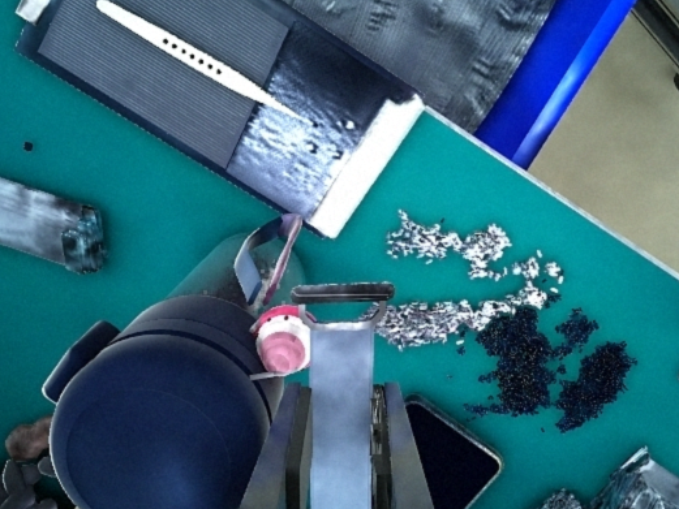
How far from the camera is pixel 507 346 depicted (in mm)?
475

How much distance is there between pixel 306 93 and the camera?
43.6 cm

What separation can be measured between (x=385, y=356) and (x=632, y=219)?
874 mm

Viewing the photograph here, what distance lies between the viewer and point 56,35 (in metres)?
0.438

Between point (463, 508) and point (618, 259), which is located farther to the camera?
point (463, 508)

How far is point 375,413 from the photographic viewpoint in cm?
18.4

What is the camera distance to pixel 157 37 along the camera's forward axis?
429mm

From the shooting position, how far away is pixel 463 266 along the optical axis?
0.465 metres

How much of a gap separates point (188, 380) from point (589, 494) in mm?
345

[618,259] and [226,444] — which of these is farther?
[618,259]

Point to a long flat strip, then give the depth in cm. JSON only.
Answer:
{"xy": [336, 352], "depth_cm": 19.9}

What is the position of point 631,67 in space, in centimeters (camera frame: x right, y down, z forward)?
(45.1, -29.0, 115.8)

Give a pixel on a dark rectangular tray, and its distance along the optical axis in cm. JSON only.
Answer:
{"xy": [340, 102], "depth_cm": 43.6}

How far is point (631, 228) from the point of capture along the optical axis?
4.029 feet

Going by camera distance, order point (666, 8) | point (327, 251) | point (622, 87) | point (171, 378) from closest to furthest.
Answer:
1. point (171, 378)
2. point (327, 251)
3. point (666, 8)
4. point (622, 87)

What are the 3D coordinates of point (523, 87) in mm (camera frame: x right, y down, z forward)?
(150, -136, 613)

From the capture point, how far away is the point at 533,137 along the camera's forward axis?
0.570 meters

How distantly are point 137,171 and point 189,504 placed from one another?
9.62 inches

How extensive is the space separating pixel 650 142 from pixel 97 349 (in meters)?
1.096
